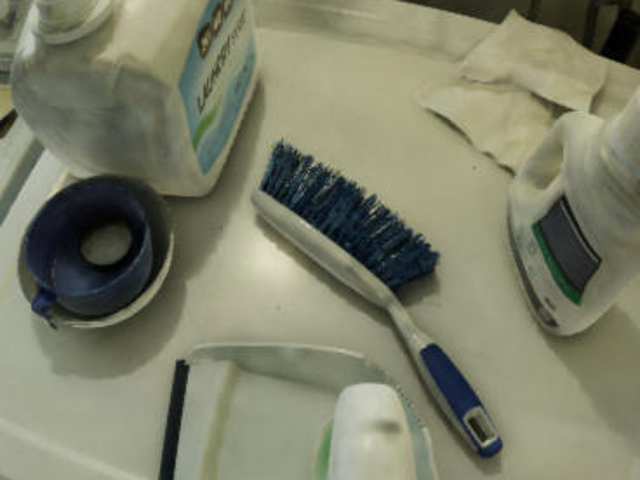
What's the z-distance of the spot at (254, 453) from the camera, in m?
approximately 0.397 m
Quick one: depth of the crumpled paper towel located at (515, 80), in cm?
approximately 58.2 cm
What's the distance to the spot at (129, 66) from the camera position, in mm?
approximately 362 mm
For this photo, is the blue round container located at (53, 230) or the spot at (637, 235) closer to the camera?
the spot at (637, 235)
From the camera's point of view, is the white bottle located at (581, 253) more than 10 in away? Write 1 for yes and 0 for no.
1
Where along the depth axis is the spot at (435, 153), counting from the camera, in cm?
approximately 54.0 cm
